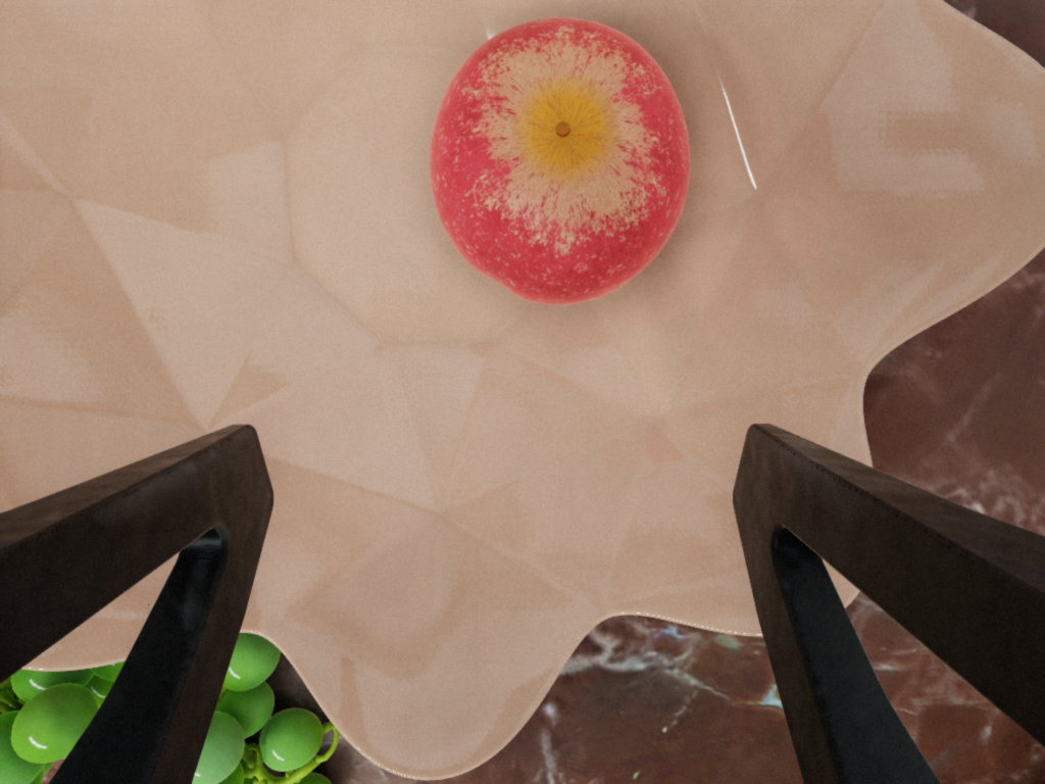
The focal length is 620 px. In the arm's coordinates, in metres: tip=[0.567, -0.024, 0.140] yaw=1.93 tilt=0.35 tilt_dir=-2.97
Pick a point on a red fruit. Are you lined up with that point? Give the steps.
Red fruit: at (607, 142)
Spot straight below the gripper: (491, 356)
Gap right in the picture ≈ 0.021 m
Gap up in the picture ≈ 0.049 m
Picture right, in the arm's axes = (cos(yaw), sin(yaw)) = (cos(1.93), sin(1.93)) = (-0.352, 0.936)
Picture up, in the arm's axes = (-sin(yaw), cos(yaw)) = (-0.936, -0.352)
Move = gap right × picture right + gap up × picture up = 0.021 × (-0.352, 0.936) + 0.049 × (-0.936, -0.352) = (-0.053, 0.002) m
Goal = tip + move = (0.567, -0.024) + (-0.053, 0.002) = (0.514, -0.022) m
Distance to move = √((-0.053)² + 0.002²) = 0.053 m
Lined up (within 0.02 m)? 0.053 ≥ 0.02, so no
